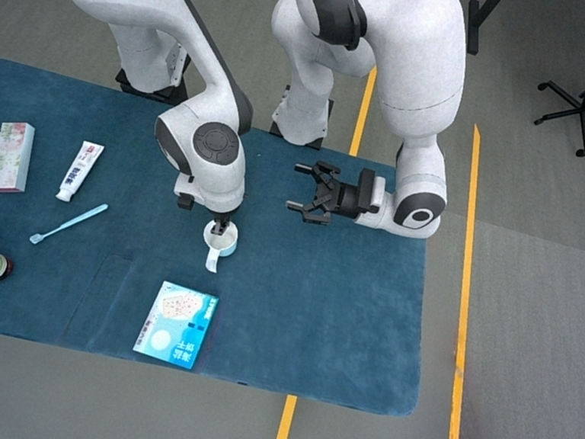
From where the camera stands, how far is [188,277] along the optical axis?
80.1 cm

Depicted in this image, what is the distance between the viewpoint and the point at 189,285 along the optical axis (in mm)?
795

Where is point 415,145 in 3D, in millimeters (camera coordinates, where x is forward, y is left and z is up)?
(617, -248, 150)

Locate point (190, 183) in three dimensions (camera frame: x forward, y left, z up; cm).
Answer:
(58.6, 19.4, 6.9)

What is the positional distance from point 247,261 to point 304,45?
54.5 centimetres

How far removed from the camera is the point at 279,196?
0.917 metres

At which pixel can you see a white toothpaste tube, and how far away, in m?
[71, 180], 0.804 m

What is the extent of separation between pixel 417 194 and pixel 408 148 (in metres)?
0.112

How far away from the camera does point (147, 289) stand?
77.7 centimetres

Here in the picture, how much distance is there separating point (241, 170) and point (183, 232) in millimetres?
413

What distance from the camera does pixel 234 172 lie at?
488 millimetres

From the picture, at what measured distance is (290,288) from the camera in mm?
834

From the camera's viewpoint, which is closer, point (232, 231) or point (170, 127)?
point (170, 127)

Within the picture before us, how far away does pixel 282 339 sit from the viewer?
78.9cm

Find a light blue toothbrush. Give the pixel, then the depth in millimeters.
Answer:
(35, 240), 760 millimeters

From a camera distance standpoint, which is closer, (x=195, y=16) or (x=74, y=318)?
(x=195, y=16)

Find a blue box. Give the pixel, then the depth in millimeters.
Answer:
(183,306), 732 millimeters

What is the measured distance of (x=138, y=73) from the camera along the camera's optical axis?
89.7 cm

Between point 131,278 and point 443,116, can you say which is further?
point 131,278

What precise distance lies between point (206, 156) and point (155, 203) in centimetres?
47.5
